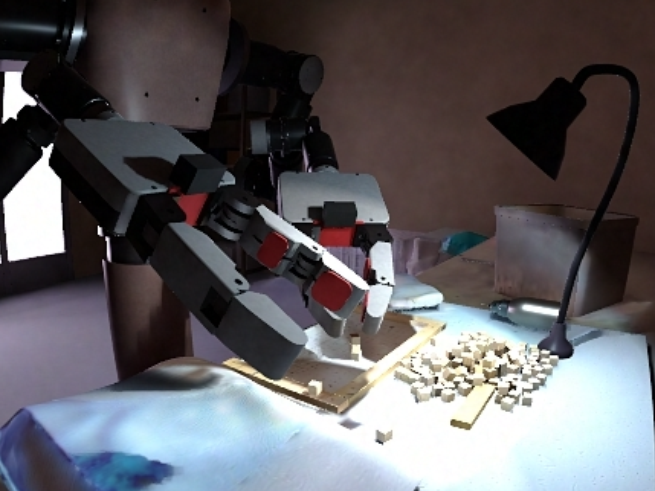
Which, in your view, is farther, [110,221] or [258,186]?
[258,186]

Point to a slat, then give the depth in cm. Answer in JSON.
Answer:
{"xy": [477, 403], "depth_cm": 39.9}

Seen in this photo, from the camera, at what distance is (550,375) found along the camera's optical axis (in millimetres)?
457

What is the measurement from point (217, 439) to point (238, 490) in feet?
0.196

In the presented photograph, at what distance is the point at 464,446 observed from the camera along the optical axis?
1.133 ft

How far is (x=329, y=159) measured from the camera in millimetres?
704

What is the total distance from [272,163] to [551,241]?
1.705 ft

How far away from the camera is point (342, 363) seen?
0.512m

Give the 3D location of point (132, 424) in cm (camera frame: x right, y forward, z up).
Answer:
(-14.7, 30.6, -13.2)

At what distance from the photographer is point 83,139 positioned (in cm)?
32.3

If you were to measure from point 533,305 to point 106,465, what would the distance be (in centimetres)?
54.7

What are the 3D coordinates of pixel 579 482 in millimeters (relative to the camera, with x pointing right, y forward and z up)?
(184, 278, -181)

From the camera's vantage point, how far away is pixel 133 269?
71.9 cm

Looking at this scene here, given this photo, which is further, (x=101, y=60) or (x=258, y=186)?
(x=258, y=186)

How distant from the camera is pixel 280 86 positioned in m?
1.021

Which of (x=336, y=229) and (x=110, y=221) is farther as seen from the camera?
(x=336, y=229)

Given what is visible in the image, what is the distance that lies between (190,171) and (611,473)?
1.328 ft

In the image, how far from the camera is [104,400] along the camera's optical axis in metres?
0.353
